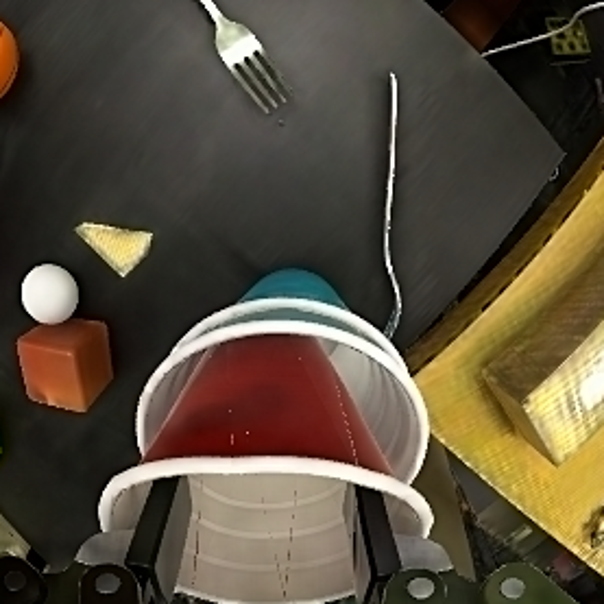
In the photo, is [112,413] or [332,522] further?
[112,413]

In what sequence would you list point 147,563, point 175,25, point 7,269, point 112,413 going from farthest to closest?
point 112,413 > point 7,269 > point 175,25 > point 147,563

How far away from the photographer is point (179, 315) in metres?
0.254

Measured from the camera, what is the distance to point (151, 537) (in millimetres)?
75

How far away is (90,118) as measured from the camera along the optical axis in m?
0.210

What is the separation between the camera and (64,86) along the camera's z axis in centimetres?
20.1

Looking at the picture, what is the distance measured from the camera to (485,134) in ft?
0.731

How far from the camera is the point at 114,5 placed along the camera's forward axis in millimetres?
185

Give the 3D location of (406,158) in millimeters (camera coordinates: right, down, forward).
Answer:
(66, -86, 226)

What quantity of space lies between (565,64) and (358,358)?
1.202 meters

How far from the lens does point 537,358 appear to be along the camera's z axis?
216 millimetres

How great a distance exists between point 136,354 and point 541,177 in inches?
12.19

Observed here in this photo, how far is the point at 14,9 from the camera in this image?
0.177 meters

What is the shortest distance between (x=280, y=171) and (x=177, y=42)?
0.347 feet

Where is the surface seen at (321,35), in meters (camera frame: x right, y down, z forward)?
(0.014, -0.158, 0.200)

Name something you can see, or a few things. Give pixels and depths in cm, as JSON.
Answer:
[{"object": "orange-red block", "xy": [51, 367], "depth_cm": 21.1}, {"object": "small tan box", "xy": [576, 354], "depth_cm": 19.8}]

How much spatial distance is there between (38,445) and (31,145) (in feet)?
0.863

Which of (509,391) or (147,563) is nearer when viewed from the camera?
(147,563)
